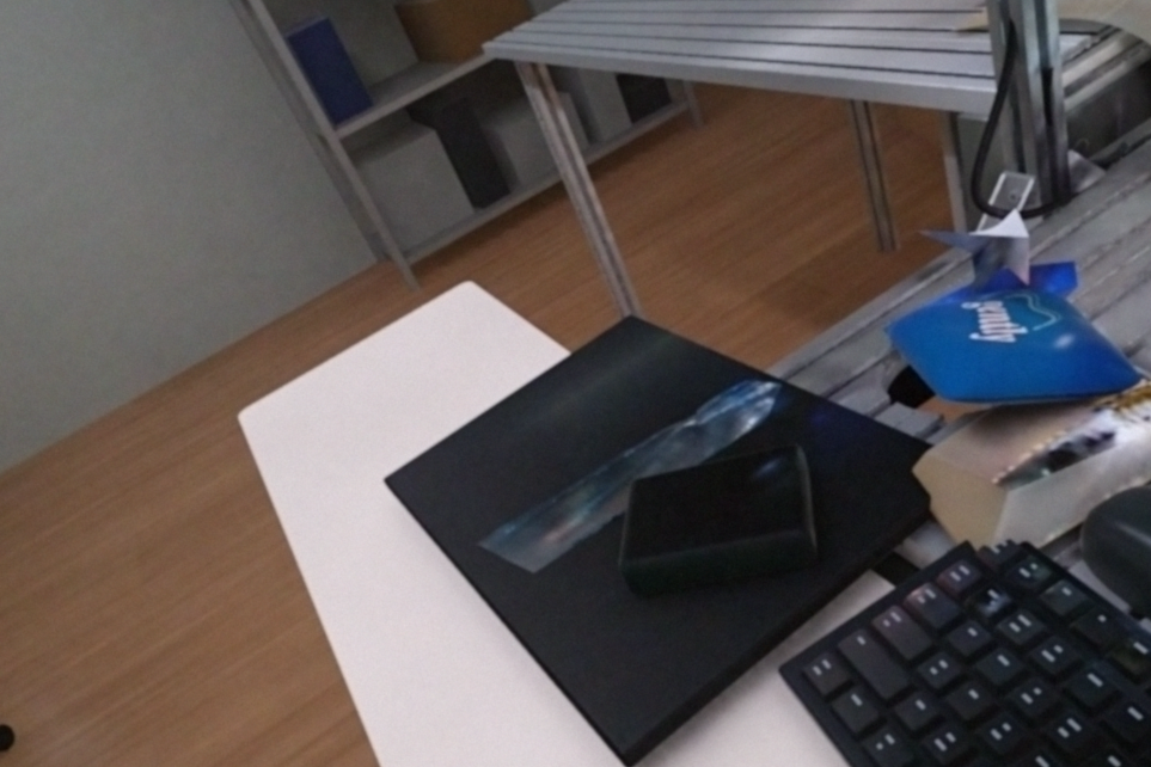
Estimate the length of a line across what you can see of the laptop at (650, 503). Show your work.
Real span ≈ 23.4 cm
Opposite edges: (504, 626), (793, 384)
Apparent span = sqrt((793 - 504)^2 + (626 - 384)^2) = 377 px
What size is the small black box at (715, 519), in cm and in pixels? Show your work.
Real span ≈ 10.0 cm
Opposite edges: (622, 536), (811, 502)
Apparent span = sqrt((811 - 622)^2 + (536 - 502)^2) = 192 px
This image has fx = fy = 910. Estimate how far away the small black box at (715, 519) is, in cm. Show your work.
Depth = focal length * real span / apparent span = 910 * 10.0 / 192 = 47.4 cm
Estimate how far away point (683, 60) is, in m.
1.066
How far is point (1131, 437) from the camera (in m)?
0.409
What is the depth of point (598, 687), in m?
0.439
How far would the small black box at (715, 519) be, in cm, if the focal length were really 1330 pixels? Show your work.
Depth = focal length * real span / apparent span = 1330 * 10.0 / 192 = 69.3 cm
